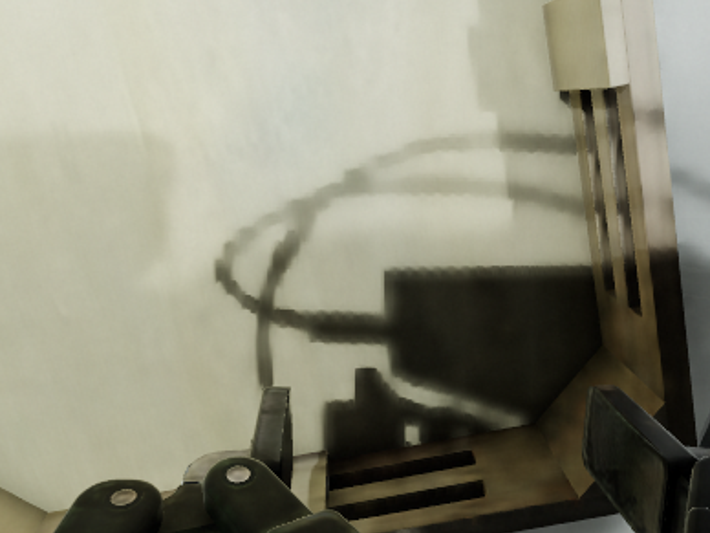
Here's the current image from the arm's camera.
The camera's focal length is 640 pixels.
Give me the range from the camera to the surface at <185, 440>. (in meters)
approximately 0.26 metres
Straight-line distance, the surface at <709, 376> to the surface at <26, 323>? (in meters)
approximately 0.27 metres
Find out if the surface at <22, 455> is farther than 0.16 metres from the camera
yep
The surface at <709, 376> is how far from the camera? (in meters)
approximately 0.26 metres
